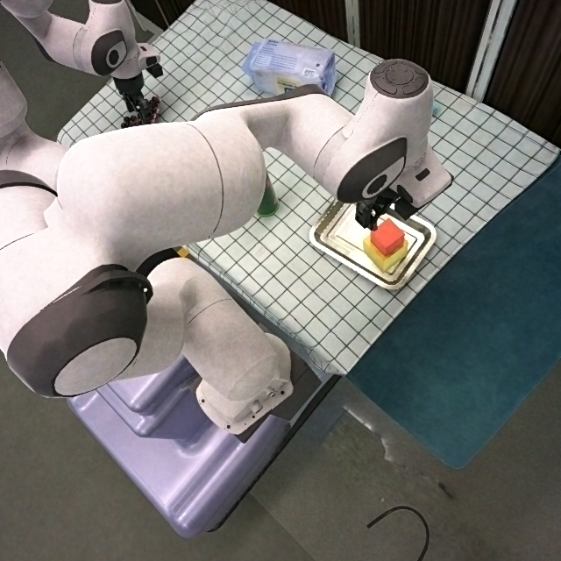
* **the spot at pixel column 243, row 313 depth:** 0.68 meters
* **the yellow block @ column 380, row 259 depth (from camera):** 0.98 meters
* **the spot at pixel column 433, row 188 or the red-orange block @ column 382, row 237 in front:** the spot at pixel column 433, row 188
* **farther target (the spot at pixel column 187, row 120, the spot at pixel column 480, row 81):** the spot at pixel column 187, row 120
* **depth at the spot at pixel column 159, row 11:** 2.06 meters
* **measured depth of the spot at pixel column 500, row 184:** 1.06 meters
